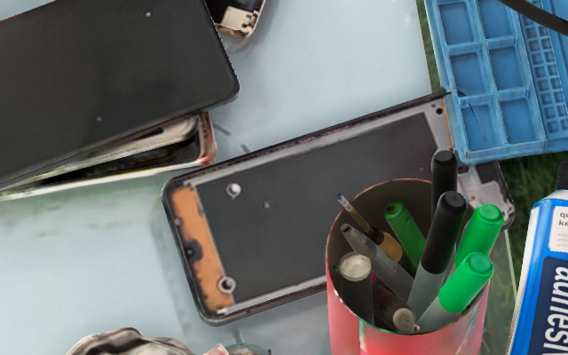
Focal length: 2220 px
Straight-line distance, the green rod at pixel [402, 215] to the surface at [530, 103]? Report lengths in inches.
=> ~5 inches
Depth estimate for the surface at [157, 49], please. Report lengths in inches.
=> ~40 inches
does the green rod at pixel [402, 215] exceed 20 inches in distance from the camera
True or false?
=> true
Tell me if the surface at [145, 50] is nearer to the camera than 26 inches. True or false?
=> false
